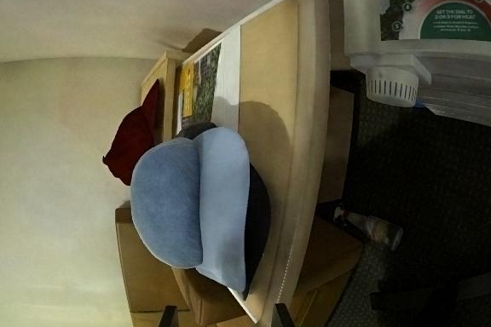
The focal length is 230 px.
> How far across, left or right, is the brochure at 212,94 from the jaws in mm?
12 mm to the left
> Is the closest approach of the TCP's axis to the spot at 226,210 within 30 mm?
no
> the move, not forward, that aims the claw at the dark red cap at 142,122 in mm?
165 mm to the left, then 190 mm up
